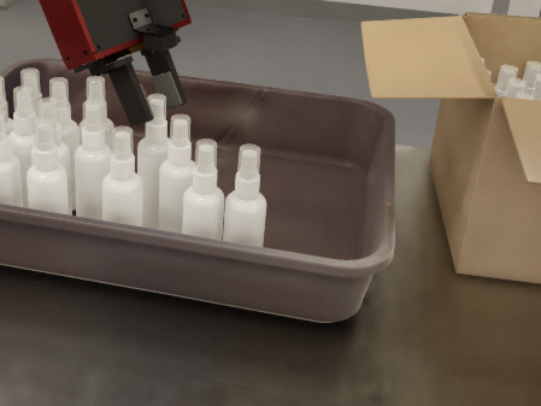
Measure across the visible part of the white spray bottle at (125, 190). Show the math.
True size ≈ 3.9 cm
Opposite edges: (102, 190), (143, 191)
Size in pixels = √((143 - 102)² + (191 - 190)²) = 41 px
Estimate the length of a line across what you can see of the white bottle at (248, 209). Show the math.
True size ≈ 3.8 cm
Opposite edges: (225, 207), (266, 211)
Size in pixels = √((266 - 225)² + (211 - 207)²) = 41 px
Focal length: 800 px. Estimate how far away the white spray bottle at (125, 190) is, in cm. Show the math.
Distance = focal length × true size / size in pixels = 800 × 3.9 / 41 = 76.1 cm
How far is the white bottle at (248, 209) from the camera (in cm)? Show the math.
Distance = focal length × true size / size in pixels = 800 × 3.8 / 41 = 74.1 cm
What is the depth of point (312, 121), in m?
1.02
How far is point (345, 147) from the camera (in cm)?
102.1
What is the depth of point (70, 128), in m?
0.86
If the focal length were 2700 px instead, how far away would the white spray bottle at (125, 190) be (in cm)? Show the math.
Distance = focal length × true size / size in pixels = 2700 × 3.9 / 41 = 256.8 cm
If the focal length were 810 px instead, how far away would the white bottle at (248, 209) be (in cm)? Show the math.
Distance = focal length × true size / size in pixels = 810 × 3.8 / 41 = 75.1 cm
